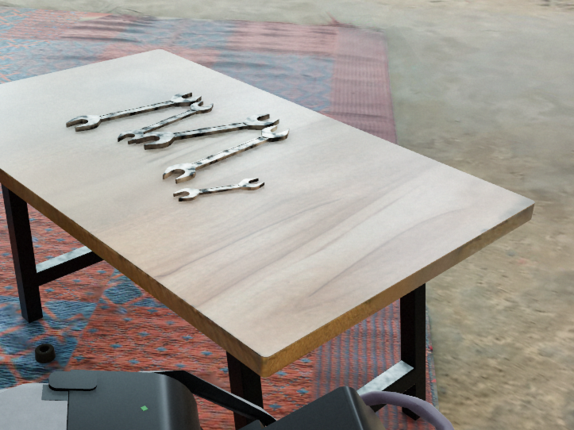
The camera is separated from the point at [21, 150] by 85 cm.
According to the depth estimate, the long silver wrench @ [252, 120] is 93 cm from the camera.
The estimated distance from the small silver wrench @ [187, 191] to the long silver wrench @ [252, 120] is 19 cm.
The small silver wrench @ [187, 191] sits 77 cm from the camera.
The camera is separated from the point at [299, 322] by 60 cm.
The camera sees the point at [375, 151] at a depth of 89 cm.
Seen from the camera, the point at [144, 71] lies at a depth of 109 cm.
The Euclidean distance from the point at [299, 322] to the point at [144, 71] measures 61 cm.
